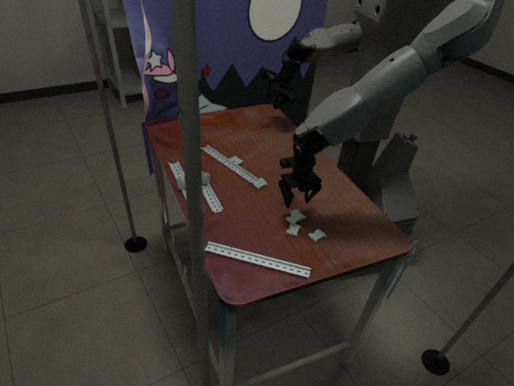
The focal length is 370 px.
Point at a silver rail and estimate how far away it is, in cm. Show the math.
Position in the image: (236, 251)
Edges: (207, 246), (309, 273)
Apparent size = sqrt((309 - 207)^2 + (273 - 246)^2) = 106 px
True size ≈ 29.3 cm
Depth = focal length * true size / apparent size = 370 * 29.3 / 106 = 102.3 cm
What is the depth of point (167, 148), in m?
1.389
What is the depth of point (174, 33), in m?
0.349
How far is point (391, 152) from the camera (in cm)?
178.6
